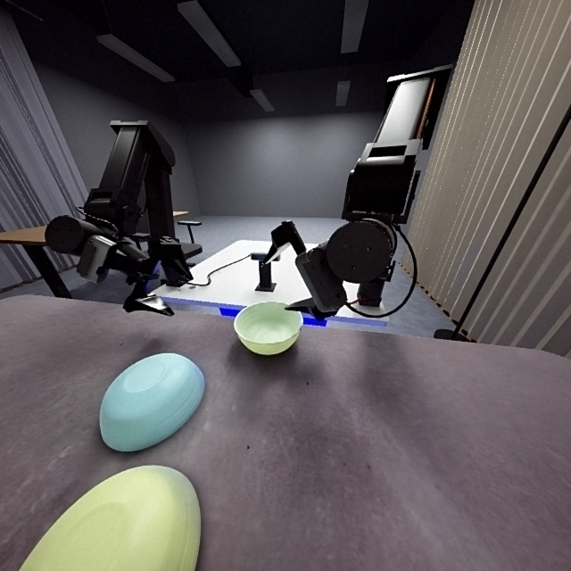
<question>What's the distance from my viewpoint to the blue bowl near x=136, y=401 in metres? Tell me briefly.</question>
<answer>Roughly 0.245 m.</answer>
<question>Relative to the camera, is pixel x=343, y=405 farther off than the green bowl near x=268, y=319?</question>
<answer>no</answer>
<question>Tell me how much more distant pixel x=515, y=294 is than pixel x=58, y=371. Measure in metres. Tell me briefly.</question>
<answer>Pixel x=515, y=294 is 0.795 m farther back.</answer>
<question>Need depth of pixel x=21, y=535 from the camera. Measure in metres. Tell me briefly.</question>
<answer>Estimated at 0.185 m.</answer>
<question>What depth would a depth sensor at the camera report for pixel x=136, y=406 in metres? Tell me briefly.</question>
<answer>I'd estimate 0.243 m.</answer>
